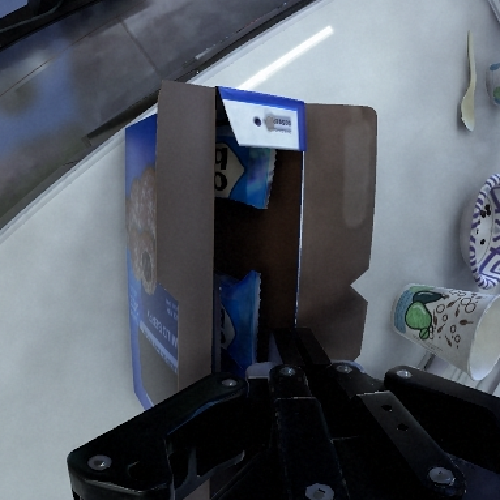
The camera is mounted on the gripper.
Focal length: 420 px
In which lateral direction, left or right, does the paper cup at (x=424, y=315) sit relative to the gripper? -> Right.
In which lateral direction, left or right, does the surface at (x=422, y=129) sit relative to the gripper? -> Right.
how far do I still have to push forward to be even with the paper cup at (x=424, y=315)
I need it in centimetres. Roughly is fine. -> 20 cm.
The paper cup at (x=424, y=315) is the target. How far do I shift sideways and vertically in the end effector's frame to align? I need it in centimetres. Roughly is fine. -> Right 18 cm; down 6 cm.
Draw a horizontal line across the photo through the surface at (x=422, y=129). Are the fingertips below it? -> Yes.
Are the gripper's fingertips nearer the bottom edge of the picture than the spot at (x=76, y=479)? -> No.
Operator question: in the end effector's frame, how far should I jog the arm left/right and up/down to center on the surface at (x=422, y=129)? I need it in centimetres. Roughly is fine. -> Right 20 cm; up 12 cm.
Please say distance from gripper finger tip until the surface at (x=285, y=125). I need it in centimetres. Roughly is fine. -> 9 cm.
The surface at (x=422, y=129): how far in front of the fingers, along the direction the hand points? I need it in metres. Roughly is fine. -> 0.26 m.
